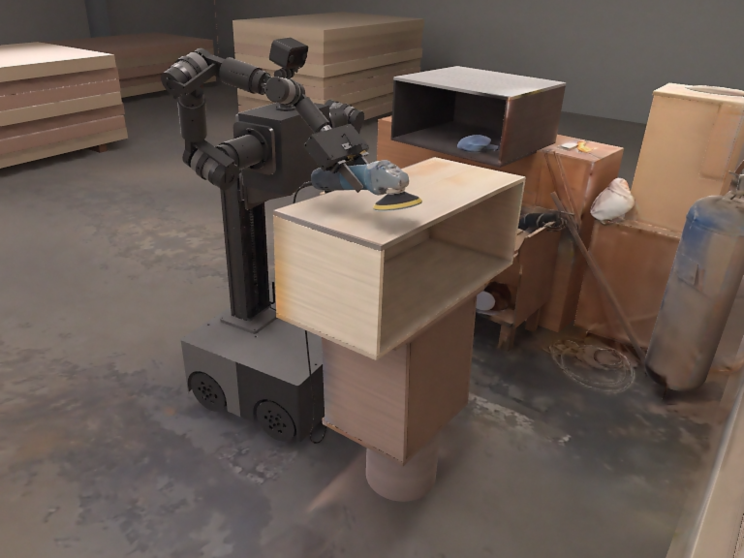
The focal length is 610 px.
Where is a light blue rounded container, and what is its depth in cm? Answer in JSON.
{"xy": [482, 143], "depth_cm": 281.3}
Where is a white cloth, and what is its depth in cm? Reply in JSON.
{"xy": [604, 207], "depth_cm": 279.3}
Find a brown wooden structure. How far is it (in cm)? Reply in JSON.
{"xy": [530, 290], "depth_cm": 286.6}
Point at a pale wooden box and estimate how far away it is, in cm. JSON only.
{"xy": [442, 246], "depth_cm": 219.5}
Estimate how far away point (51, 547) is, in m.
1.938
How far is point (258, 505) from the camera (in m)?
2.118
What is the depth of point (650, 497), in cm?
220.0
